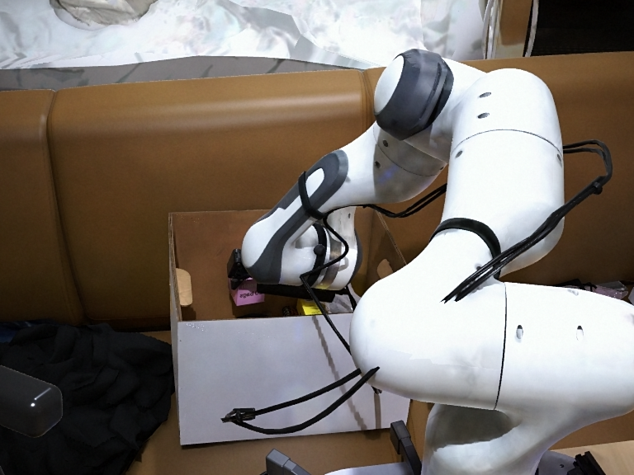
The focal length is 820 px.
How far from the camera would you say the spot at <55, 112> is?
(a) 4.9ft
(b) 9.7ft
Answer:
a
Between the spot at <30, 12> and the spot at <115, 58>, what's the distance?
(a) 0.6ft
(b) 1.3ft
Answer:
b
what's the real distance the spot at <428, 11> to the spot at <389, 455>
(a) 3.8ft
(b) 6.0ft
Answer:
a
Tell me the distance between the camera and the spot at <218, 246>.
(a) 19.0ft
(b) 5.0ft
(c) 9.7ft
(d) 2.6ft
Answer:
b
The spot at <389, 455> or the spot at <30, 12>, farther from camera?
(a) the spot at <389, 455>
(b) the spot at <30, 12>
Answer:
b
